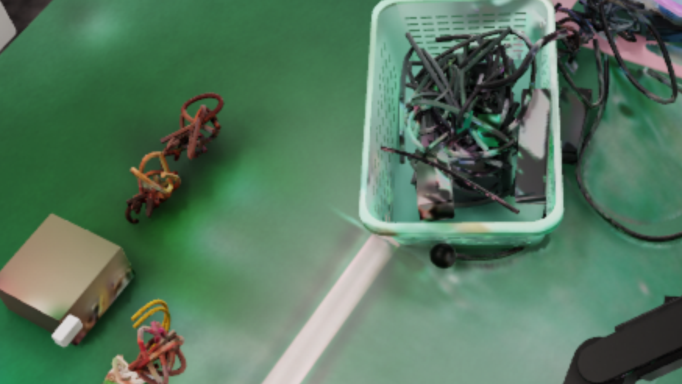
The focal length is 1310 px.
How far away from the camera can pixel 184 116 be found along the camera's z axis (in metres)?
1.98

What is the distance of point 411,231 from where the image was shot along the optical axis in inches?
67.94

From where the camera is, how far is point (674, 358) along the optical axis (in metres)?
1.30

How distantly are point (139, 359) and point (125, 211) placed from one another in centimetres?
31.8

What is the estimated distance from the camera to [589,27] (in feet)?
6.50

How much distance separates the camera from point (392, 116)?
1.97 metres

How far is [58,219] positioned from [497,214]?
2.072 feet

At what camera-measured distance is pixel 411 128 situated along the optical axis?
5.924 ft

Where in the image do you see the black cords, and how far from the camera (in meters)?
[459, 142], 1.795 meters

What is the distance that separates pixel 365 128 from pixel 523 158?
9.31 inches

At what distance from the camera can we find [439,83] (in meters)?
1.84

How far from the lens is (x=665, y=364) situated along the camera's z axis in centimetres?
129.9

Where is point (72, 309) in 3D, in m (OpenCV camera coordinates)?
(-0.371, 0.163, 1.805)

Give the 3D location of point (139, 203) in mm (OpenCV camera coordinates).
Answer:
(-296, 18, 1929)

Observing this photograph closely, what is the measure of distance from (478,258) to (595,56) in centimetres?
38.1
